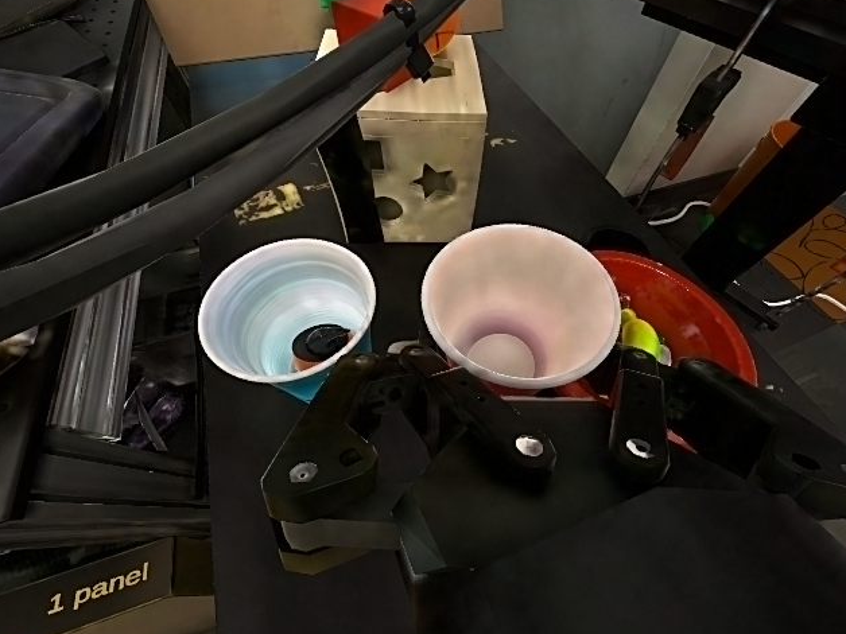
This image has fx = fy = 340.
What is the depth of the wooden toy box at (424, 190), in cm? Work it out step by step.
Actual size ≈ 13.6 cm
Endpoints: (331, 188), (476, 192)
Size in pixels = √((476 - 331)² + (192 - 188)²) = 145 px
Depth = focal length × actual size / size in pixels = 340 × 13.6 / 145 = 31.9 cm
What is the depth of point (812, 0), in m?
0.28
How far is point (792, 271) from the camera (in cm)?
139.0
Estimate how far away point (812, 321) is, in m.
1.26
